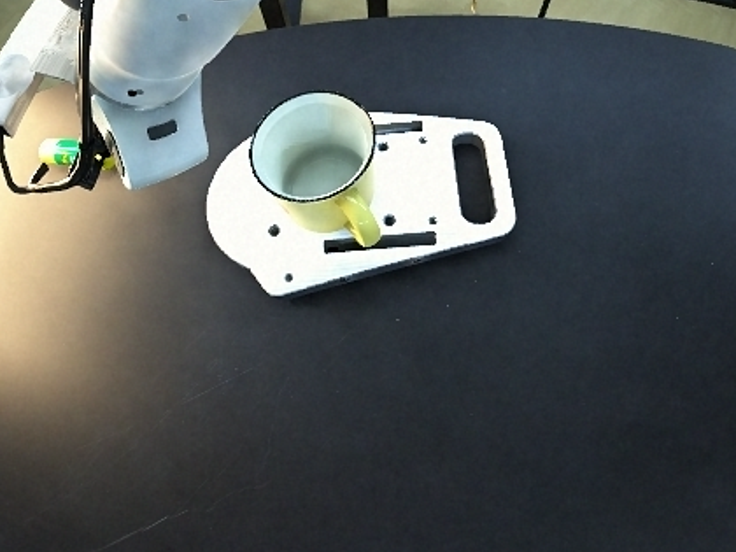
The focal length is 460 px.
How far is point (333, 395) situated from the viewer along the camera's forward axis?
1.263 ft

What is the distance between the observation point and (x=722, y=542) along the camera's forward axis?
310 mm

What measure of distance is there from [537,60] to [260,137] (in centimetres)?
32.6

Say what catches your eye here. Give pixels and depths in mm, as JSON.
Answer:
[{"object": "yellow cup", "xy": [309, 132], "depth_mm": 380}]

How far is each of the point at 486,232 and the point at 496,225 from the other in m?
0.012

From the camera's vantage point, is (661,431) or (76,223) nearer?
(661,431)

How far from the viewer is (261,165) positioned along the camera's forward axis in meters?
0.335

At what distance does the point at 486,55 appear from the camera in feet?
1.511

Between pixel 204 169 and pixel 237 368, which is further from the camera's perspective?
pixel 204 169

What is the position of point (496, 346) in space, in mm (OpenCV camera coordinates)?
(111, 61, 384)

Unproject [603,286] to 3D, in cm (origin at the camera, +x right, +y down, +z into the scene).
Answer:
(21.9, 0.9, 38.8)

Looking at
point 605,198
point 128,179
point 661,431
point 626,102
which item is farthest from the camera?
point 626,102

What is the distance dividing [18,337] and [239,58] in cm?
40.9

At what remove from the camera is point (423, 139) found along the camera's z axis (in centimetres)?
41.9

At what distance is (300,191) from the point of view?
0.402 m

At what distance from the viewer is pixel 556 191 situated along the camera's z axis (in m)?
0.414

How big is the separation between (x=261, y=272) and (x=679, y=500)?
1.475ft

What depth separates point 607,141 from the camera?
0.425 m
